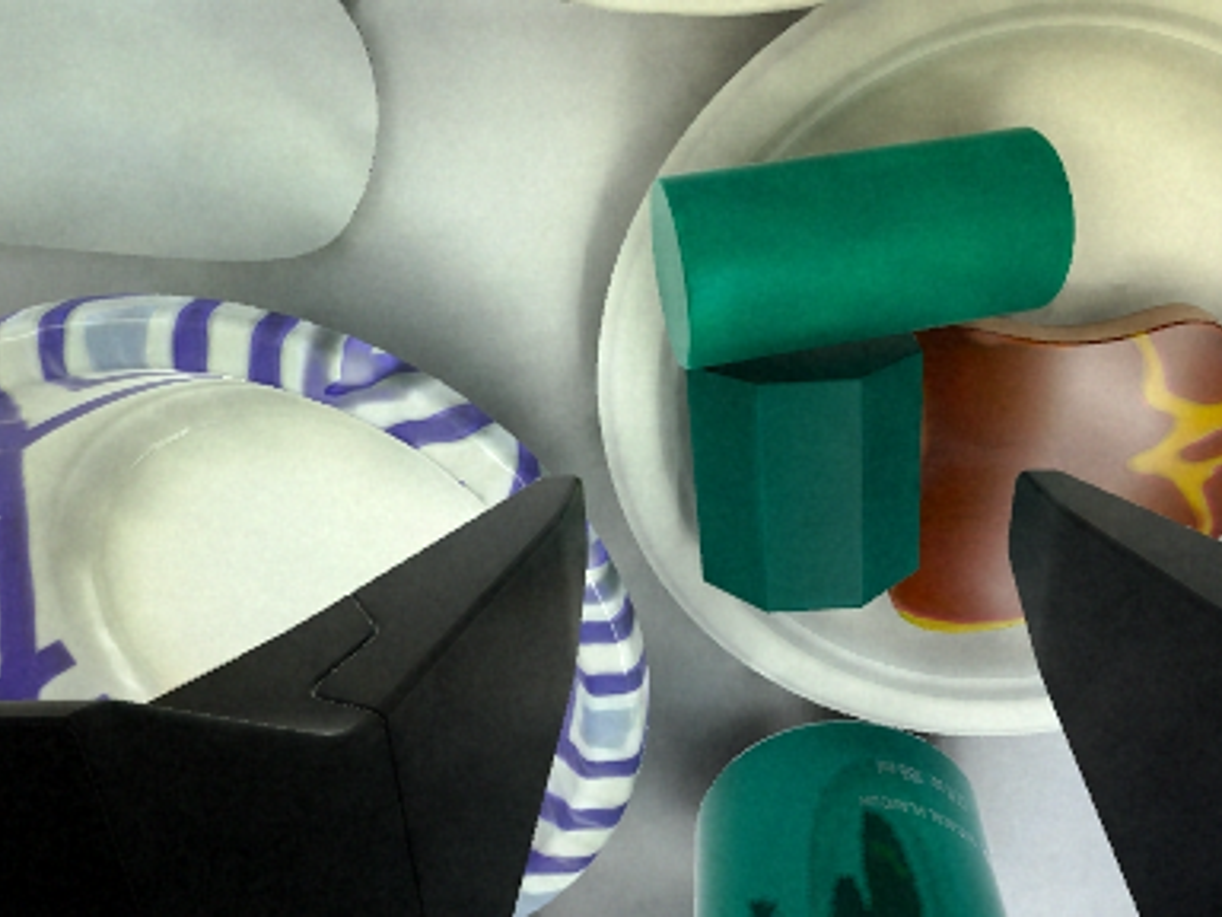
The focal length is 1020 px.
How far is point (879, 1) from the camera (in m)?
0.151
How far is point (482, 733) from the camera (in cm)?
7.5
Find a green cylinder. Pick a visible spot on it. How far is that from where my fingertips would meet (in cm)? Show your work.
Where the fingertips would meet: at (798, 520), depth ≈ 11.1 cm
Green cylinder: at (921, 202), depth ≈ 14.8 cm
Forward = object depth - fingertip depth = 14.8 - 11.1 = 3.7 cm
Right of the fingertips ≈ 2.0 cm
Down from the fingertips ≈ -4.4 cm
Straight-line distance = √(forward² + right² + down²) = √(3.7² + 2.0² + (-4.4)²) = 6.1 cm
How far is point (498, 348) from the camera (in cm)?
19.5
